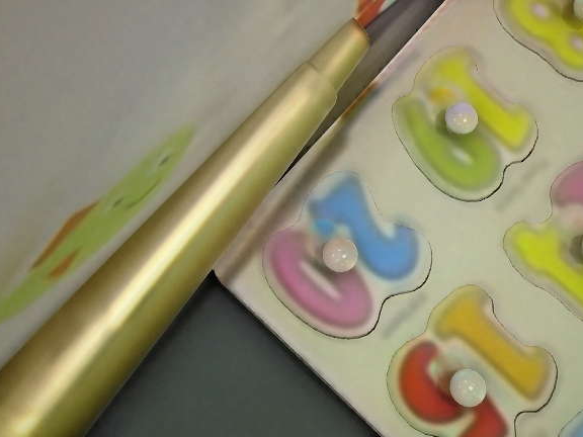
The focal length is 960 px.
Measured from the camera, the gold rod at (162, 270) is 278 mm away.
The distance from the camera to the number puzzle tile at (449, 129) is 317 mm.
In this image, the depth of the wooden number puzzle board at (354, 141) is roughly 316 mm.
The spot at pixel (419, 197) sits 312 mm from the camera.
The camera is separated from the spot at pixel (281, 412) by 301 mm.
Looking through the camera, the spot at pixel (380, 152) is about 316 mm away.
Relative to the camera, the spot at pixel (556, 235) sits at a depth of 309 mm.
